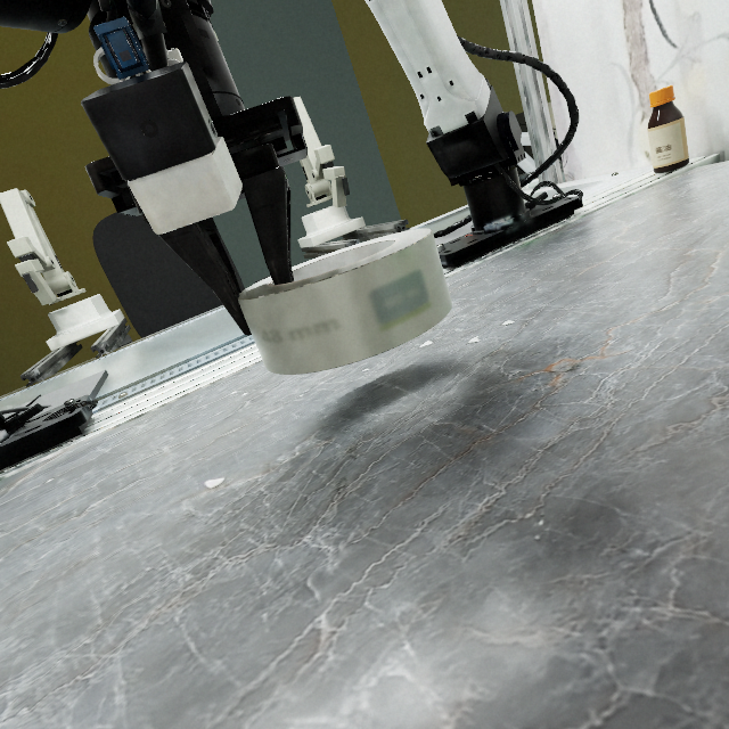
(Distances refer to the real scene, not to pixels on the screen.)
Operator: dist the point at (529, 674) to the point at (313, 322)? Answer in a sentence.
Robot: The Euclidean distance from the point at (529, 674) to the point at (313, 322) measures 0.164 meters.
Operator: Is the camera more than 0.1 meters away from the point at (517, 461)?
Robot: yes
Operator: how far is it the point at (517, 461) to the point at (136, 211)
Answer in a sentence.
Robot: Going straight from the point at (517, 461) to the point at (136, 211) covers 0.228 meters.
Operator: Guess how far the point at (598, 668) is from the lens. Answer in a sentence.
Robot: Looking through the camera, the point at (598, 668) is about 0.117 meters away.
